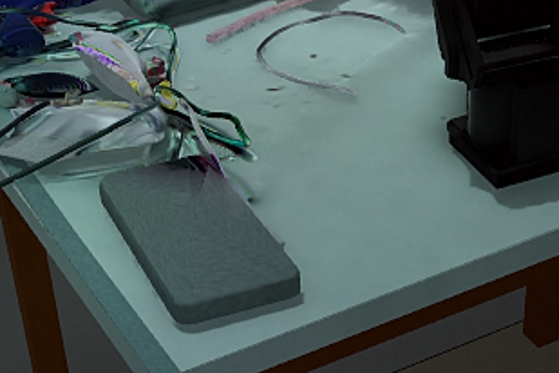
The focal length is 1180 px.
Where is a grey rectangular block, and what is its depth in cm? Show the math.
Pixel: (190, 256)
Edges: (143, 271), (249, 206)
Size in pixels = √((249 − 143)² + (271 − 206)²) = 124 px
Actual size ≈ 8.3 cm
Distance from the camera = focal length × actual size / size in pixels = 1180 × 8.3 / 124 = 79.0 cm
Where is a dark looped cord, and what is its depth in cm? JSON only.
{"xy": [113, 29], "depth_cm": 98.9}
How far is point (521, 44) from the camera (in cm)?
74.1
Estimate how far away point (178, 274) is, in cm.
70.8
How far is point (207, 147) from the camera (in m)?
0.83
